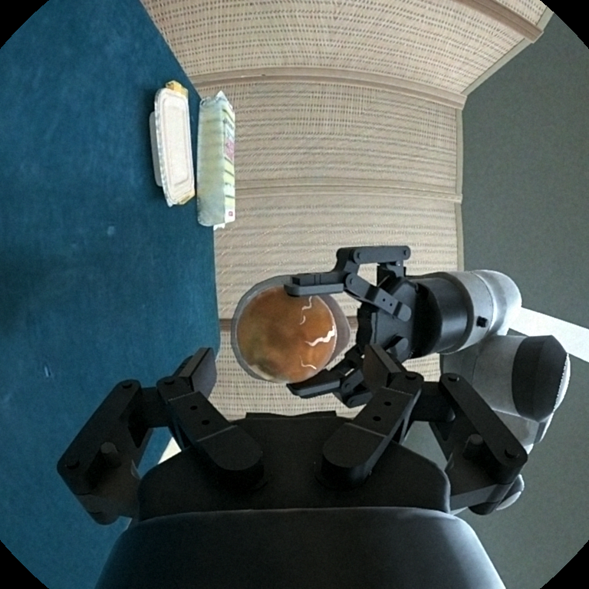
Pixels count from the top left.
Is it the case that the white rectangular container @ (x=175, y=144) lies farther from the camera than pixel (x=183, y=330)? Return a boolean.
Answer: false
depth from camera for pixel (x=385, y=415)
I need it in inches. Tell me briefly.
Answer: The depth of pixel (x=385, y=415) is 2.8 inches.
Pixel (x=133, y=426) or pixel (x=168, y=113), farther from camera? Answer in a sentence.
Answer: Between pixel (x=168, y=113) and pixel (x=133, y=426), the one that lies farther from the camera is pixel (x=168, y=113).
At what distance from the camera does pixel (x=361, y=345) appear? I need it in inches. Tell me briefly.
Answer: The camera's distance to pixel (x=361, y=345) comes out to 8.4 inches.
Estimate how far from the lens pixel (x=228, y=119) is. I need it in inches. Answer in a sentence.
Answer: From where the picture was taken, pixel (x=228, y=119) is about 20.6 inches away.
